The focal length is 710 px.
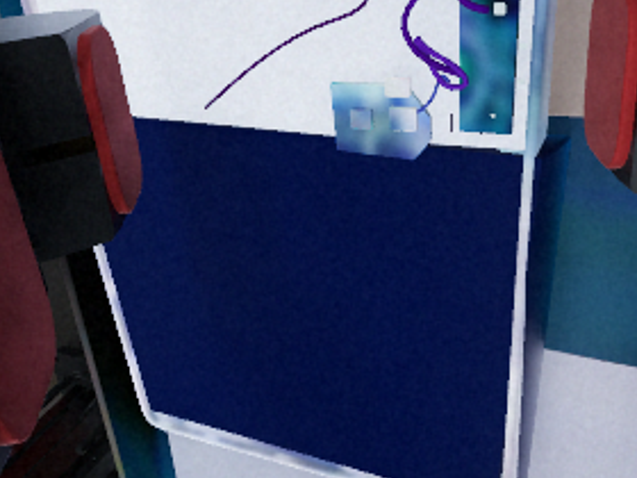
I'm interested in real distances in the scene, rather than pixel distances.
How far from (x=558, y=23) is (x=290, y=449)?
179 mm

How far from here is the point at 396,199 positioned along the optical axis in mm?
203

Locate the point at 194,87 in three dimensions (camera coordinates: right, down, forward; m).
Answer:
(-0.037, -0.045, 0.218)

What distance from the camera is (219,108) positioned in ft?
0.71

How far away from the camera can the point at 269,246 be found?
23.1 cm

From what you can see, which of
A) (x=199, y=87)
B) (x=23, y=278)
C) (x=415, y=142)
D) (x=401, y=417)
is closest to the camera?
(x=23, y=278)

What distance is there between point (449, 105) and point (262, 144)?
0.191ft

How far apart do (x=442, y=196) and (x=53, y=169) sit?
0.347 ft

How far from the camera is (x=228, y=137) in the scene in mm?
219

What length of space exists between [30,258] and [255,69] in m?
0.13

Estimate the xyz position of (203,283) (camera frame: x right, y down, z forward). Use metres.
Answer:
(-0.041, 0.016, 0.252)

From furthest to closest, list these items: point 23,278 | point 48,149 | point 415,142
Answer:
point 415,142
point 48,149
point 23,278

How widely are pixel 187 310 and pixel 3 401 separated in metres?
0.19

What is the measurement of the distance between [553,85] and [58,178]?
125 mm

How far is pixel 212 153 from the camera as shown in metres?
0.22

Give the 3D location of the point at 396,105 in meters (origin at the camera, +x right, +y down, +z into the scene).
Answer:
(0.021, -0.035, 0.190)

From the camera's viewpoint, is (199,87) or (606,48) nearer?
(606,48)

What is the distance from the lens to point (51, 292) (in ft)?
2.74

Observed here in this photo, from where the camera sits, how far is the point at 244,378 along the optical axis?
0.872ft

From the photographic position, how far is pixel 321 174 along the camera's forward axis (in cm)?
21.0

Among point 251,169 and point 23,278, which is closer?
point 23,278

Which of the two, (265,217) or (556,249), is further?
(265,217)

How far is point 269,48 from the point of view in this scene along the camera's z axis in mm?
201
